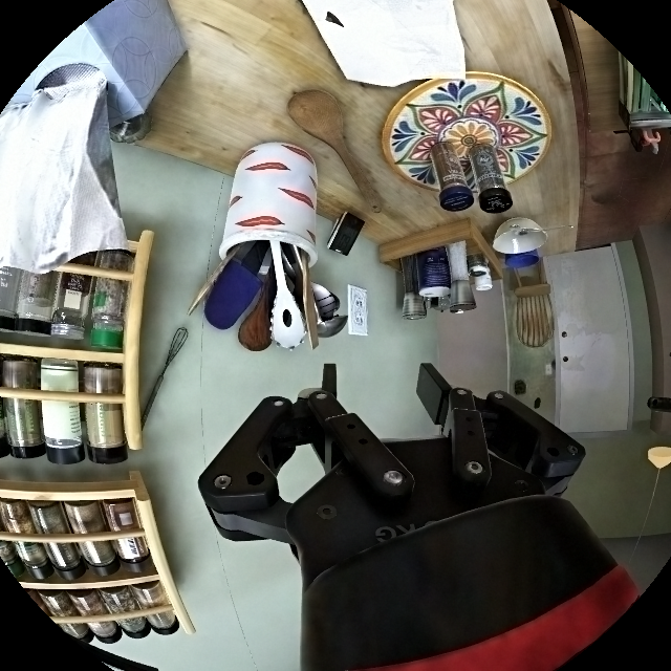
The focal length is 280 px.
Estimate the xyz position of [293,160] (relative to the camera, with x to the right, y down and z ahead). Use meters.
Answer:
(-0.061, -0.252, 0.342)

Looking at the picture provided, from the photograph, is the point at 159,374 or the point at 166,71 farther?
the point at 159,374

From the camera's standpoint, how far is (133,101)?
121 mm

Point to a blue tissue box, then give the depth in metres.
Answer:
(125, 104), 0.121 metres

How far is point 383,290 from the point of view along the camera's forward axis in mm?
729

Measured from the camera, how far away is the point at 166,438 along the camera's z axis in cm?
31.5

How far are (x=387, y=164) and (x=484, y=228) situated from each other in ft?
1.11

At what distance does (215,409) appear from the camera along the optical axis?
37.7 centimetres

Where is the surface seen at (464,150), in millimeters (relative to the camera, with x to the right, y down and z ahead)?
(203, -290, 333)

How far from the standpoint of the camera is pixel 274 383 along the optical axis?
1.506 feet

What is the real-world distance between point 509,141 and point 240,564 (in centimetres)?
82.3

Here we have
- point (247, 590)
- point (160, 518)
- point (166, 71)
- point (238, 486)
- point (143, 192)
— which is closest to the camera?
point (238, 486)

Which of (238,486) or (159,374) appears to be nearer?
(238,486)

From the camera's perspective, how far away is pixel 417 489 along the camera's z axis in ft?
0.23

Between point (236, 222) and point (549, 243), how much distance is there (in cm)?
80.6

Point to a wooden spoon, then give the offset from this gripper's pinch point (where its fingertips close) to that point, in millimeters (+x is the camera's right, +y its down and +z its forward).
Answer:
(309,114), offset (-60, -320, 118)

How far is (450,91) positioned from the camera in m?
0.22

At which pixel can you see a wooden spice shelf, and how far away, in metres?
[142, 495], 0.214 metres

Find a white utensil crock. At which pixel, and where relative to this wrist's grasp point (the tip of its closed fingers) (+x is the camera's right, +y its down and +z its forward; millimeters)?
(264, 208), offset (-116, -188, 151)

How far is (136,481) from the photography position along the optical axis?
0.24m

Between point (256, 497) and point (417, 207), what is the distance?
59.3 centimetres
